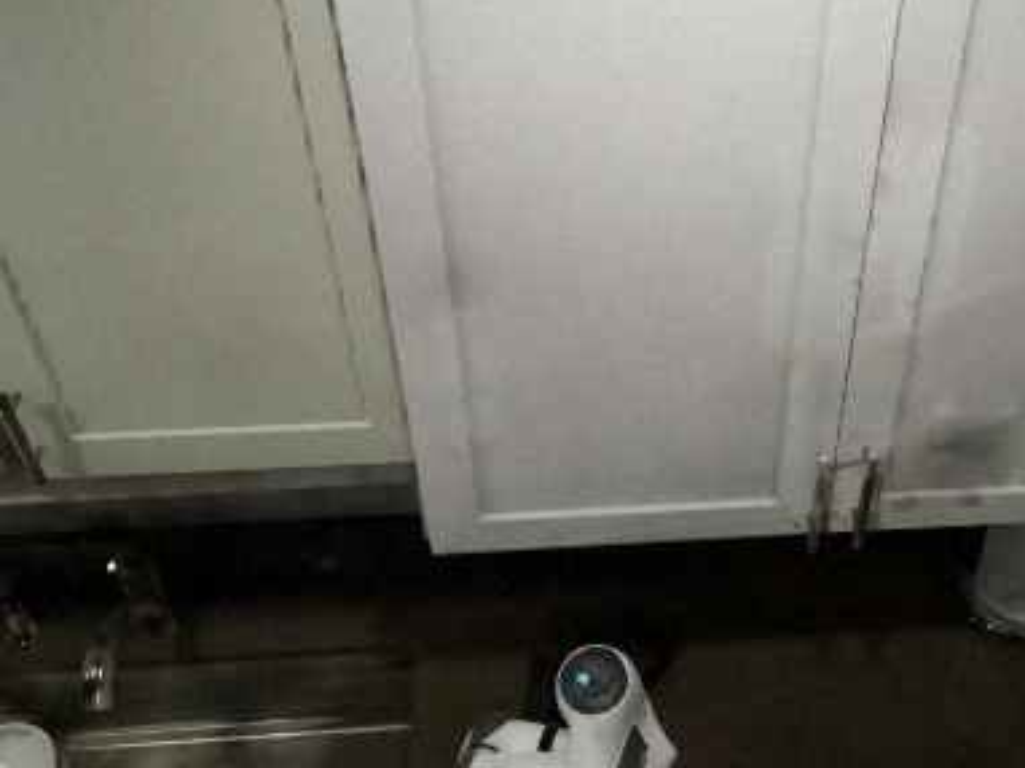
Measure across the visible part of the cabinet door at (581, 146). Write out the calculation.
Actual size: about 44.6 cm
Endpoints: (359, 146), (879, 146)
Apparent size = 879 - 359 = 520 px
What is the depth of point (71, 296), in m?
1.194
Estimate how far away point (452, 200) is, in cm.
114.7
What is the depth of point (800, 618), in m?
1.917
